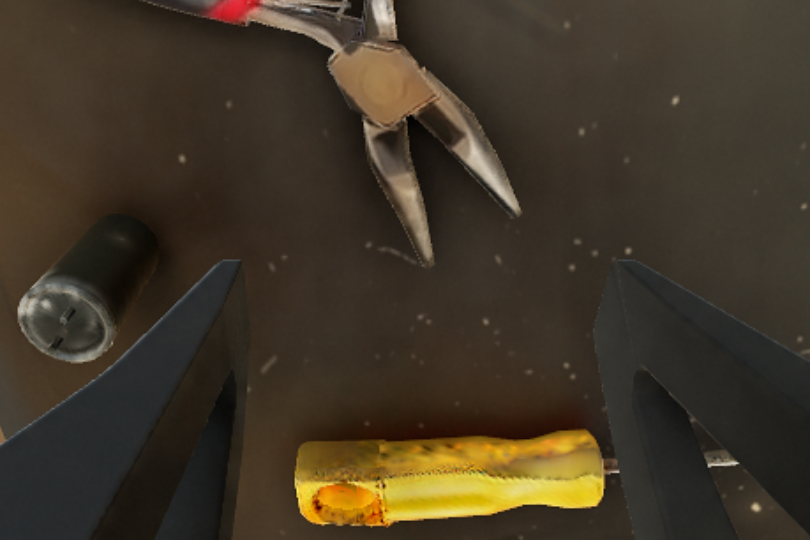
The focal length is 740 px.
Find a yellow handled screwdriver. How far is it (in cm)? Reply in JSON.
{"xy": [410, 489], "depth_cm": 15.4}
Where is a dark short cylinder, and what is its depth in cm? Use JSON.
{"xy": [73, 327], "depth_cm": 12.0}
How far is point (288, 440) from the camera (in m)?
0.167
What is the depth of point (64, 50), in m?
0.133
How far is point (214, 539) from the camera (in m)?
0.084
